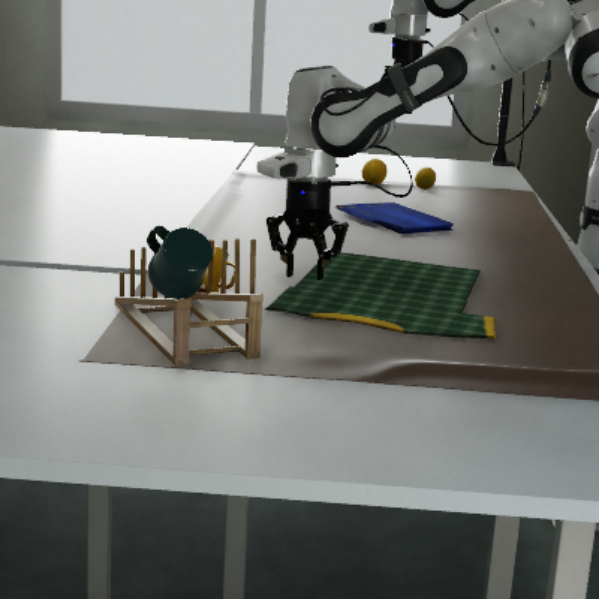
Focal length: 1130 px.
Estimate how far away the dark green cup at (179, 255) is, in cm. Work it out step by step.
Physical size: about 9.6 cm
Opposite edges: (179, 227), (179, 299)
Size in pixels = 299 - 227 = 72 px
Distance from the camera = focal length * physical size / size in pixels = 1130 * 9.6 / 72 = 150.7 cm
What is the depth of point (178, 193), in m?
2.64
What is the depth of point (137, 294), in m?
1.84
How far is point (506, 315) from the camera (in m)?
1.86
